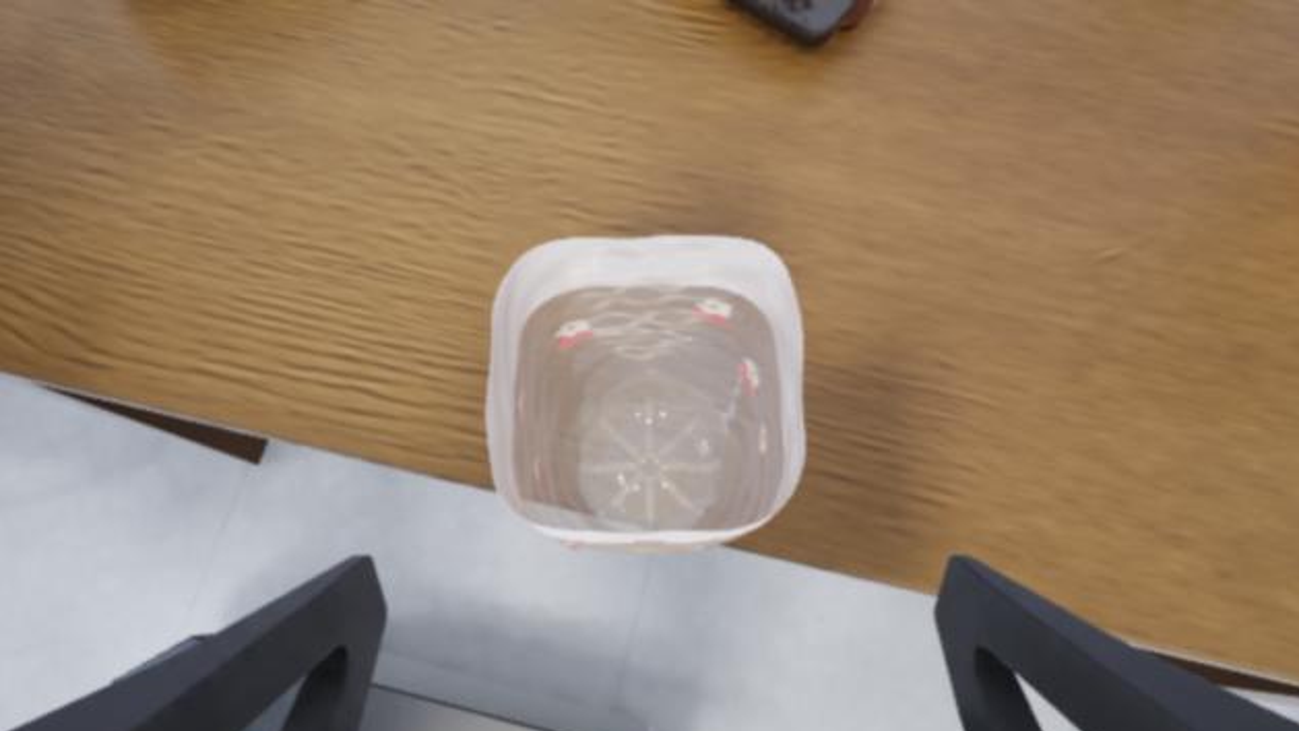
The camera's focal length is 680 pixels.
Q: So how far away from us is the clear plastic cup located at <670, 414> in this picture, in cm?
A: 23.6 cm
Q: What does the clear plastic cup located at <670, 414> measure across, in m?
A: 0.068 m
